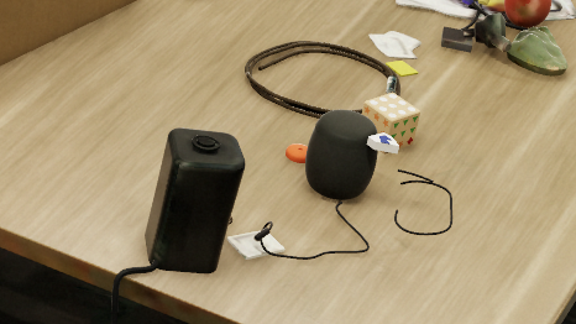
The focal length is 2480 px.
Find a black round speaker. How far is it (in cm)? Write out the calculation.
Location: (346, 156)
Edges: (312, 188), (371, 120)
Size in pixels = √((371 − 312)² + (188 − 120)²) = 90 px
True size ≈ 11.9 cm
Depth = focal length × true size / size in pixels = 2480 × 11.9 / 90 = 327.9 cm
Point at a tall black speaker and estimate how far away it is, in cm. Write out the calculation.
Location: (203, 199)
Edges: (177, 271), (211, 131)
Size in pixels = √((211 − 177)² + (271 − 131)²) = 144 px
True size ≈ 18.0 cm
Depth = focal length × true size / size in pixels = 2480 × 18.0 / 144 = 310.0 cm
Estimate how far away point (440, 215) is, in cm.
329.0
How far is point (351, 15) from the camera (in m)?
3.74
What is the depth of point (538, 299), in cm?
315.1
